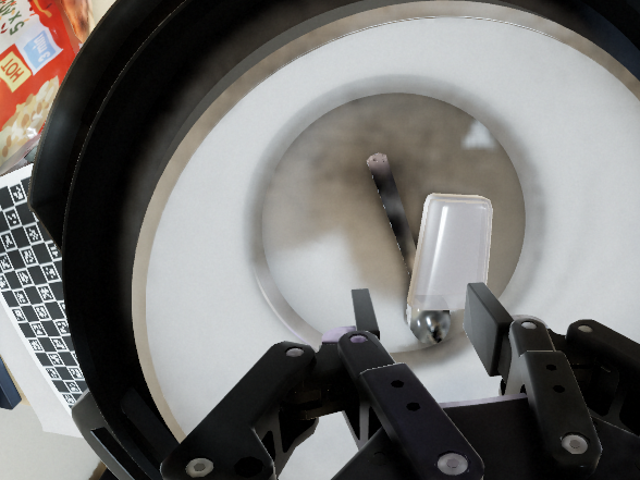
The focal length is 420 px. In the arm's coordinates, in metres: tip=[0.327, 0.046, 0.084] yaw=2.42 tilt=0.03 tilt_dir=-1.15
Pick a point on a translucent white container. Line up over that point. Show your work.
Translucent white container: at (459, 262)
Going straight down, the gripper lands at: (388, 234)
Error right in the picture ≈ 0.045 m
Error up in the picture ≈ -0.015 m
Picture right, in the arm's axes = (cos(yaw), sin(yaw)) = (cos(2.42), sin(2.42)) = (-0.751, 0.661)
Picture up, in the arm's axes = (-sin(yaw), cos(yaw)) = (-0.661, -0.751)
Move = error right * picture right + error up * picture up = 0.045 * (-0.751, 0.661) + (-0.015) * (-0.661, -0.751) = (-0.024, 0.041) m
Target = tip + move = (0.327, 0.046) + (-0.024, 0.041) = (0.303, 0.087) m
Length of the move = sqrt((-0.024)^2 + 0.041^2) = 0.048 m
Already lined up (within 0.02 m)? 0.048 >= 0.02, so no
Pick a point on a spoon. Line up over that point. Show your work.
Spoon: at (384, 173)
Going straight down, the gripper lands at: (388, 234)
Error right in the picture ≈ -0.002 m
Error up in the picture ≈ 0.041 m
Picture right, in the arm's axes = (cos(yaw), sin(yaw)) = (cos(2.42), sin(2.42)) = (-0.751, 0.661)
Picture up, in the arm's axes = (-sin(yaw), cos(yaw)) = (-0.661, -0.751)
Move = error right * picture right + error up * picture up = -0.002 * (-0.751, 0.661) + 0.041 * (-0.661, -0.751) = (-0.026, -0.032) m
Target = tip + move = (0.327, 0.046) + (-0.026, -0.032) = (0.301, 0.014) m
Length of the move = sqrt((-0.026)^2 + (-0.032)^2) = 0.041 m
Already lined up (within 0.02 m)? 0.041 >= 0.02, so no
